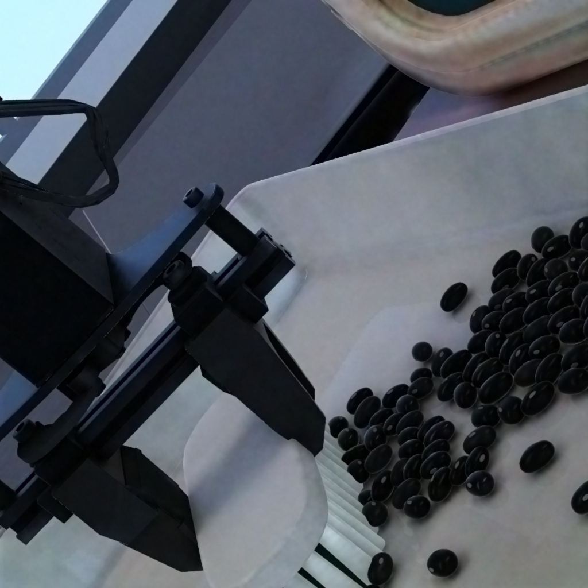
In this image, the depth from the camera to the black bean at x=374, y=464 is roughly 50.8 cm.
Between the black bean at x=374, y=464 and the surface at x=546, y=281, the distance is 6.3 cm.
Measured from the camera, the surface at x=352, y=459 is 52.0 cm away.
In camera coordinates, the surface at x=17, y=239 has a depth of 47.2 cm.
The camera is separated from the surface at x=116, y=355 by 48.8 cm.
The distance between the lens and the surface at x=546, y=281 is 50.1 cm.
